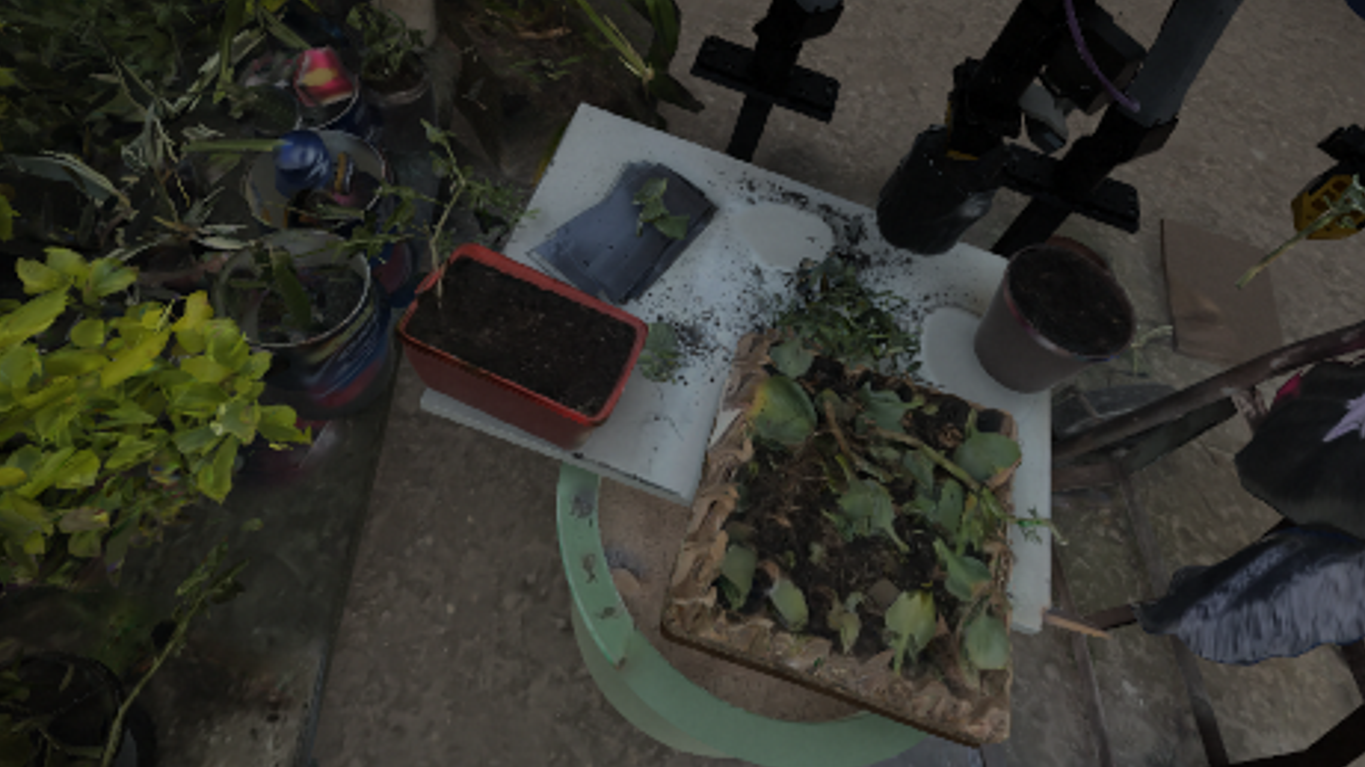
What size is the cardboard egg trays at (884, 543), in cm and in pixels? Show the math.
Real span ≈ 29.8 cm
Opposite edges: (699, 481), (1006, 584)
Span in the image = √((1006 − 699)² + (584 − 481)²) = 324 px
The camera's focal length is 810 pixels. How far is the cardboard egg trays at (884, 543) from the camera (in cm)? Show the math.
Depth = focal length × real span / span in the image = 810 × 29.8 / 324 = 74.5 cm
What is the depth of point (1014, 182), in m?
1.138
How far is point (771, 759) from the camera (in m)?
0.702
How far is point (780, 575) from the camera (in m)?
0.690
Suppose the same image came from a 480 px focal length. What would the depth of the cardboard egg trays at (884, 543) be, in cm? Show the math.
Depth = focal length × real span / span in the image = 480 × 29.8 / 324 = 44.1 cm
